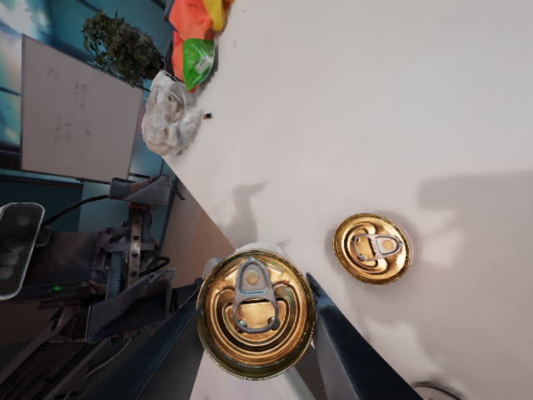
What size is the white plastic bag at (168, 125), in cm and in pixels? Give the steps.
Real size ~ 25.0 cm
Edge pixels: (161, 155), (180, 82)
Size in pixels = sqrt((180 - 161)**2 + (155 - 82)**2) = 75 px
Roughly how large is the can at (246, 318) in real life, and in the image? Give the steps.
Real size ~ 5.4 cm
Edge pixels: (204, 349), (305, 278)
Size in pixels = sqrt((305 - 204)**2 + (349 - 278)**2) = 123 px
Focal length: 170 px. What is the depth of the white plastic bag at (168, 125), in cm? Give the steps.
Distance from the camera = focal length * real size / size in pixels = 170 * 25.0 / 75 = 56.7 cm
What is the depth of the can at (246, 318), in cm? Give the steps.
Distance from the camera = focal length * real size / size in pixels = 170 * 5.4 / 123 = 7.5 cm
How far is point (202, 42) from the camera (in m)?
0.460
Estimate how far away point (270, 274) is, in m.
0.082
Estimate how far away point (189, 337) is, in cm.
7.0
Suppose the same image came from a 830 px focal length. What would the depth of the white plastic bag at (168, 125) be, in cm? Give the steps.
Distance from the camera = focal length * real size / size in pixels = 830 * 25.0 / 75 = 276.7 cm
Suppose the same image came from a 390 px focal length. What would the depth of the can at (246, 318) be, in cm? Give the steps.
Distance from the camera = focal length * real size / size in pixels = 390 * 5.4 / 123 = 17.1 cm
